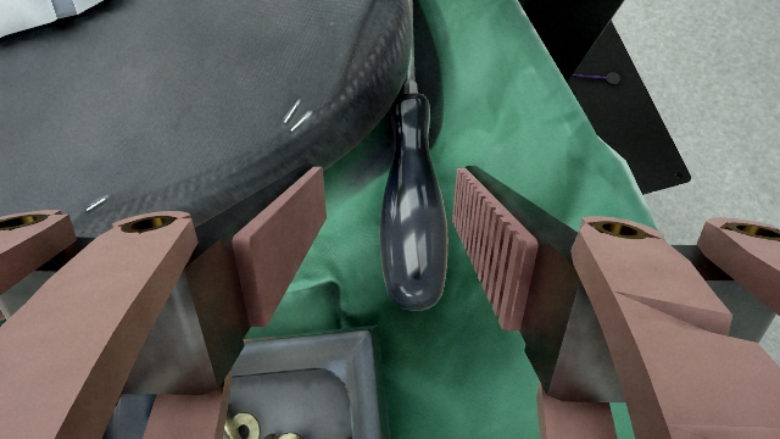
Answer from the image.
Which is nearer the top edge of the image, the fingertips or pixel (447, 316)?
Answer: The fingertips
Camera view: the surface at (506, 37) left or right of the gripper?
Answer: right
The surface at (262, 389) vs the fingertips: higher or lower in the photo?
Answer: Lower
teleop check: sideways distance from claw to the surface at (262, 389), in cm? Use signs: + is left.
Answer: +6.7
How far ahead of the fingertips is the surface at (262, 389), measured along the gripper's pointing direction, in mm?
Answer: 9
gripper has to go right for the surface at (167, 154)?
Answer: Nope
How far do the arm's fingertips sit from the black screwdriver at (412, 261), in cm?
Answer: 3.8
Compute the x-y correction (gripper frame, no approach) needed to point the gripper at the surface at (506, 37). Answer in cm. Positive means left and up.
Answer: -6.9, +6.5
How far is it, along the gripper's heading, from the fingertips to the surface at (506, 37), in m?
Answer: 0.109
